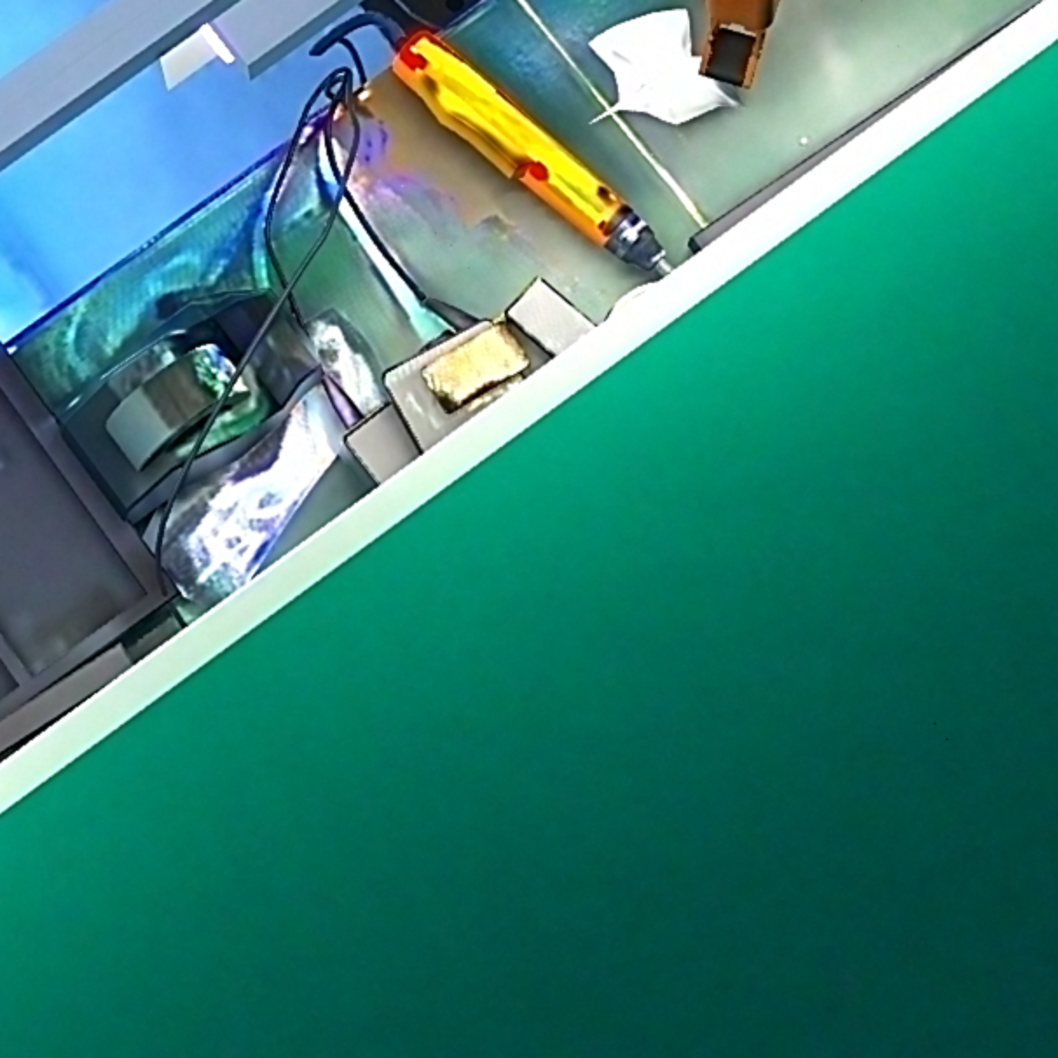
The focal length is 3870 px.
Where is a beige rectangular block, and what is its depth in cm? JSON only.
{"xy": [489, 353], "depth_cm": 222.9}
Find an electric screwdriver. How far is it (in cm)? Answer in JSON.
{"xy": [522, 140], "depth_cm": 233.0}
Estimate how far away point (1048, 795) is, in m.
1.834
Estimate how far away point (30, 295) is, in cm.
309.7
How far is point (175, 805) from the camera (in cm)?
186.1
